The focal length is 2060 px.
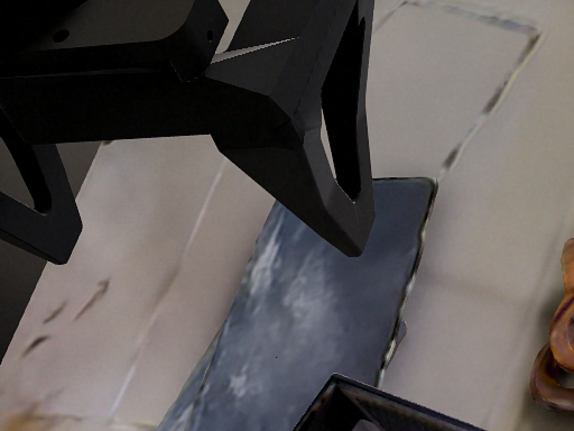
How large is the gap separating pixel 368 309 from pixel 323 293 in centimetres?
1.7

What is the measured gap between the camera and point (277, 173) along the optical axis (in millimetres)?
460

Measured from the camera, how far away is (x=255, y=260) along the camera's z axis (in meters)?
0.597

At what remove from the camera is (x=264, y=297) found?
1.927ft

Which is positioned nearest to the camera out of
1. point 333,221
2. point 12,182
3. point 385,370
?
point 333,221

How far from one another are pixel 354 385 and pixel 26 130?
95mm

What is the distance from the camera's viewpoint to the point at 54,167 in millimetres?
551

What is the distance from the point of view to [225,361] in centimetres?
57.9

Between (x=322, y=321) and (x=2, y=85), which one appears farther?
(x=322, y=321)

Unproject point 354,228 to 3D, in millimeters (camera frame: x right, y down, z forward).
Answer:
(17, 3, 504)

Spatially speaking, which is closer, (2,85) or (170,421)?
(2,85)

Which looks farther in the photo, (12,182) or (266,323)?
(12,182)

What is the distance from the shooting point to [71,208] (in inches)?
21.94

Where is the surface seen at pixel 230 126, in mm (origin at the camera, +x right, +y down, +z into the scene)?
(-12, -19, 444)

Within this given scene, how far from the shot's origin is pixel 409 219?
22.88 inches

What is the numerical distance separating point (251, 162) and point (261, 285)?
139 mm

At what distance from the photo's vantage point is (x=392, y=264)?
0.574 m

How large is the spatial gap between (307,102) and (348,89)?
0.050 meters

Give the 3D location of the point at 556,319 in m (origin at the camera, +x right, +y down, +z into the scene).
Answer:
(0.070, 0.027, 0.537)

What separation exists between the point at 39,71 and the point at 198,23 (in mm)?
39

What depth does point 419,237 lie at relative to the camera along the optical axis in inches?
22.66

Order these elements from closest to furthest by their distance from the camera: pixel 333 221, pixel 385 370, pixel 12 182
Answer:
1. pixel 333 221
2. pixel 385 370
3. pixel 12 182
